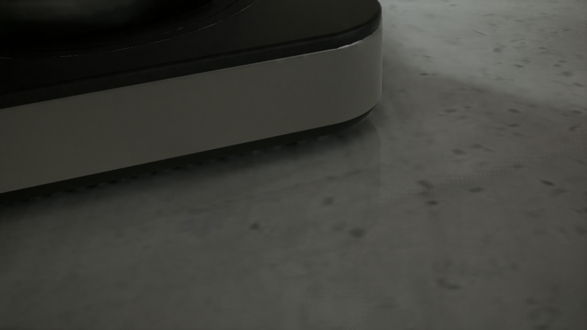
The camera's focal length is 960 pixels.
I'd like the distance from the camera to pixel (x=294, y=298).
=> 9.8 inches
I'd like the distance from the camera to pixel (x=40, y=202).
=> 11.5 inches
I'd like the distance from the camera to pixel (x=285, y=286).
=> 10.0 inches
